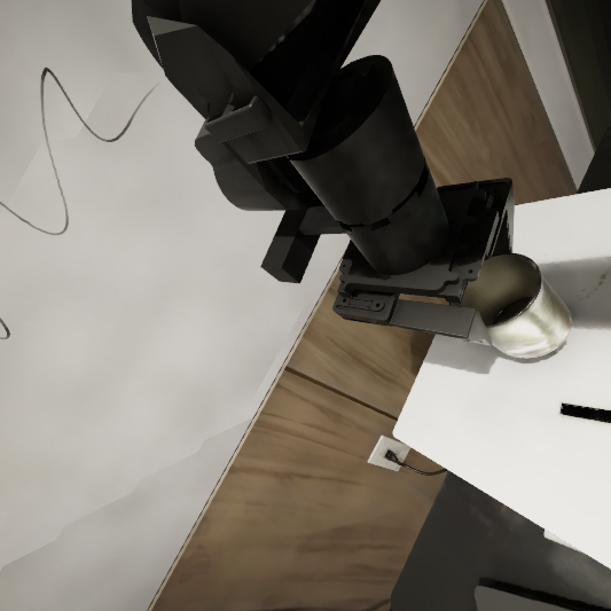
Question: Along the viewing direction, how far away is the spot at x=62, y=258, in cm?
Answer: Maybe 41.2cm.

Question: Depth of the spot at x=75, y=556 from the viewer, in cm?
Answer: I'd estimate 47.7cm.

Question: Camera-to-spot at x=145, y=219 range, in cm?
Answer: The camera is 45.4cm from the spot at x=145, y=219.

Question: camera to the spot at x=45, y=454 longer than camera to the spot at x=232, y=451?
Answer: No.

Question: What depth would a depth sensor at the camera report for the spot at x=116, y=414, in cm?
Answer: Estimated at 47.5cm.

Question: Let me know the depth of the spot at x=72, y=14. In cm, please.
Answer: Its depth is about 38.4cm.

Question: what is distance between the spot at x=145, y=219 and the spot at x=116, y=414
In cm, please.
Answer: They're about 31.2cm apart.

